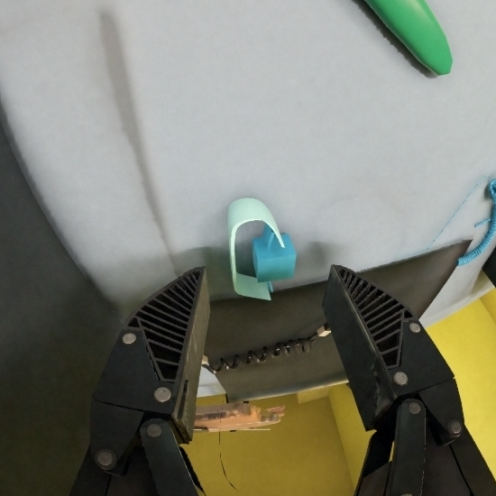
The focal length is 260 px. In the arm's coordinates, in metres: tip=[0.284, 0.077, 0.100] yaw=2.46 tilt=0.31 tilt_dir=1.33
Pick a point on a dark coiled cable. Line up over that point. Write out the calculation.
Dark coiled cable: pixel (285, 351)
Spot straight below the gripper: (263, 267)
Gap right in the picture ≈ 0.030 m
Gap up in the picture ≈ -0.131 m
Picture right, in the arm's axes = (cos(yaw), sin(yaw)) = (cos(2.46), sin(2.46)) = (-0.777, 0.630)
Picture up, in the arm's axes = (-sin(yaw), cos(yaw)) = (-0.630, -0.777)
Move = gap right × picture right + gap up × picture up = 0.030 × (-0.777, 0.630) + (-0.131) × (-0.630, -0.777) = (0.059, 0.121) m
Target = tip + move = (0.284, 0.077) + (0.059, 0.121) = (0.343, 0.198) m
Distance to move = √(0.059² + 0.121²) = 0.135 m
Lined up before moving (within 0.02 m)? 0.135 ≥ 0.02, so no
